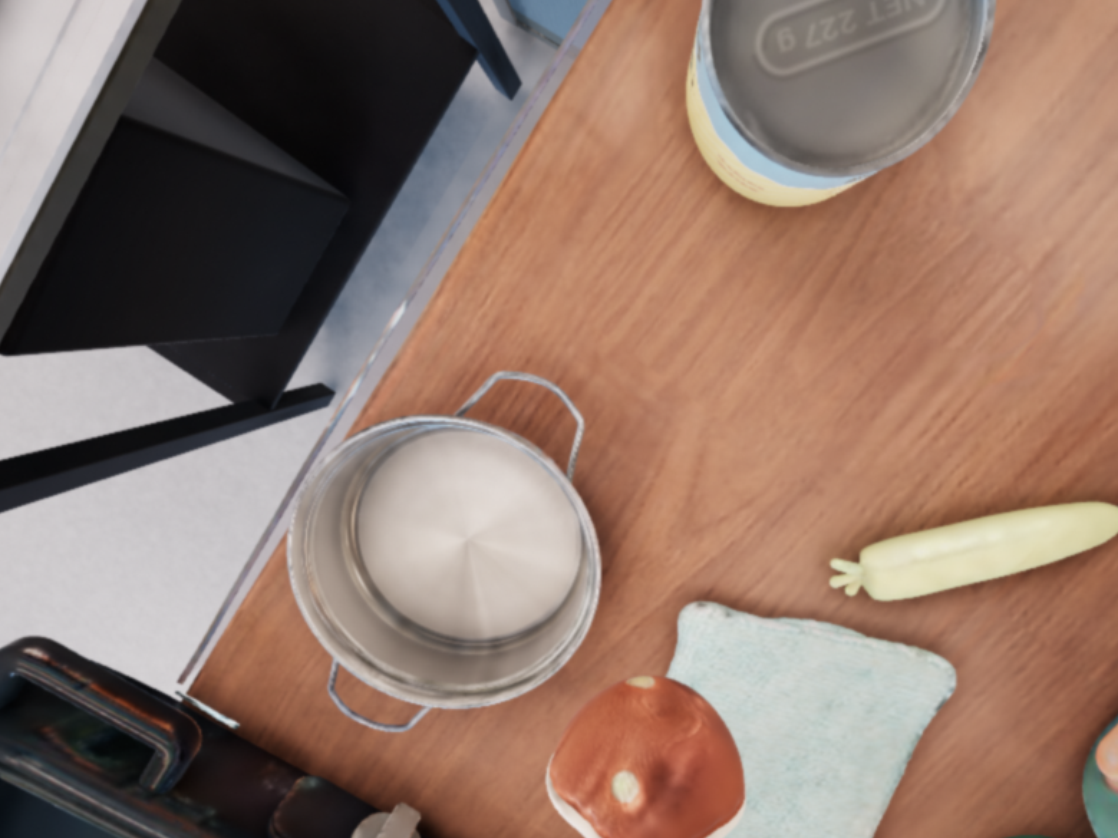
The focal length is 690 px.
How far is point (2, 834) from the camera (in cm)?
26.9
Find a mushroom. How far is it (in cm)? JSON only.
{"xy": [633, 756], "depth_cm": 15.8}
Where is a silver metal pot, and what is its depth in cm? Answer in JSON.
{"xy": [406, 524], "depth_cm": 24.6}
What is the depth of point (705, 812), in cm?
15.9
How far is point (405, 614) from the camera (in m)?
0.26
